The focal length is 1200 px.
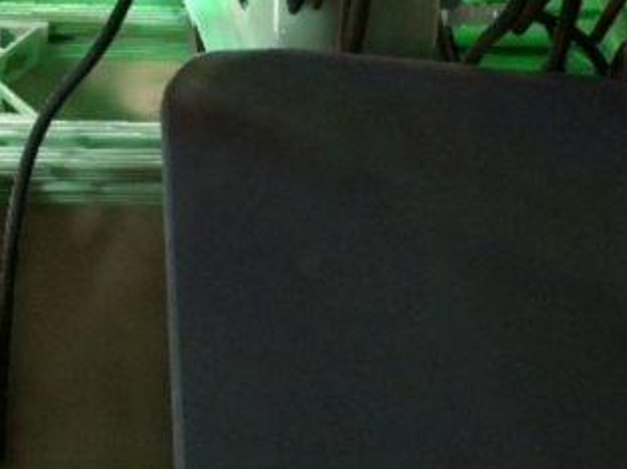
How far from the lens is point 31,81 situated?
0.79m

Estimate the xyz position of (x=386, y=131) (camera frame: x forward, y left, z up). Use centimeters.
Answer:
(60.3, -3.5, 5.1)

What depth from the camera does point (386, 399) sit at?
50.9 cm

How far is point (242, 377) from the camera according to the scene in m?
0.50

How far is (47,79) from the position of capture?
0.79m

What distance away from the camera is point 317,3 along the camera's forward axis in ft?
2.27

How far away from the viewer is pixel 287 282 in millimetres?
535

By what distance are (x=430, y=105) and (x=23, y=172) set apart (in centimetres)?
23.4

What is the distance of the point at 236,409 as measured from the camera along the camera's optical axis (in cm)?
49.1

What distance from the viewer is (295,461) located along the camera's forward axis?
48.2 centimetres

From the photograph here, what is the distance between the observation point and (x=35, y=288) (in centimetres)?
69.2

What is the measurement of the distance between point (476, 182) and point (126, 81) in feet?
1.00

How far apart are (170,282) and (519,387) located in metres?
0.16

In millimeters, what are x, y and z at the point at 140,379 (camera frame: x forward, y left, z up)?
(670, 97, -82)

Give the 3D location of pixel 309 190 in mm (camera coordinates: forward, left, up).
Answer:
(570, 2, 21)
